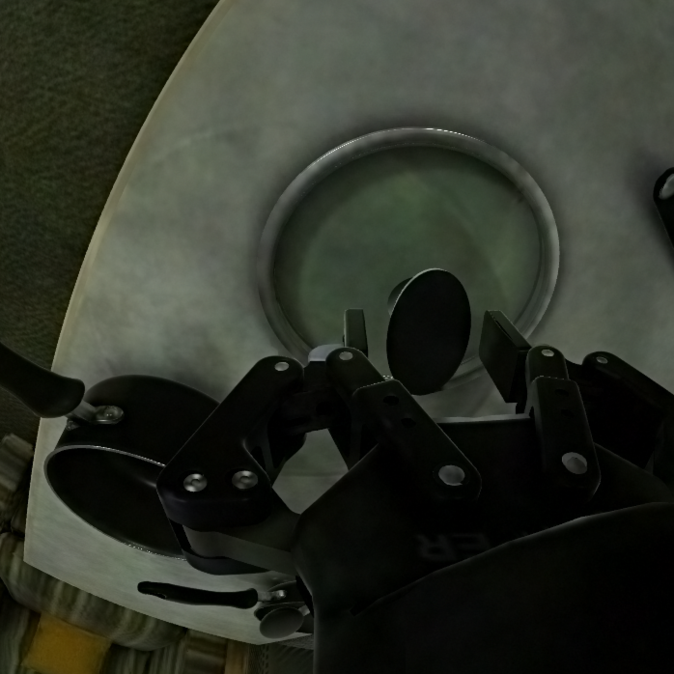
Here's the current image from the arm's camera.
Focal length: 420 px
The depth offset of the small black frying pan seen at (267, 598) relative to the small black saucepan seen at (133, 413) is twenty-two centimetres.
Looking through the camera, the point at (1, 445) is about one hundred two centimetres away.
The distance between the camera and the point at (557, 312) comes out to twenty-two centimetres.
Of the point at (228, 504) and the point at (11, 504), the more distant from the viewpoint is the point at (11, 504).
The distance from the camera to the point at (646, 221) is eighteen centimetres.
Seen from the camera, the point at (406, 647) lies at a depth of four centimetres.
